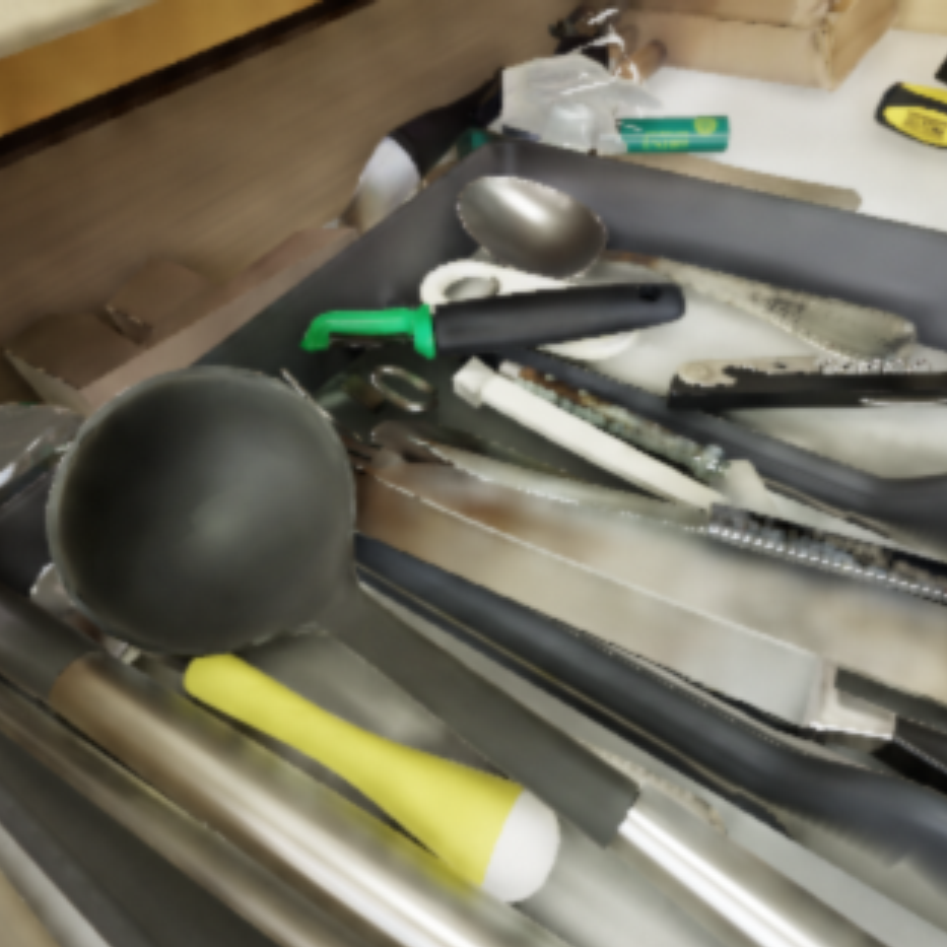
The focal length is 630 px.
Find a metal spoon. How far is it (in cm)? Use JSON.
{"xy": [577, 235], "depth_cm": 33.1}
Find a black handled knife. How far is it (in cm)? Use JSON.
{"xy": [759, 601], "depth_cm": 19.2}
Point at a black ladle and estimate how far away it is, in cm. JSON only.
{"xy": [165, 470], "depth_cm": 20.0}
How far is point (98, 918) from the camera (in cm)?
13.3
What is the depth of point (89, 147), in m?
0.27
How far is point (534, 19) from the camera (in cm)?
46.2
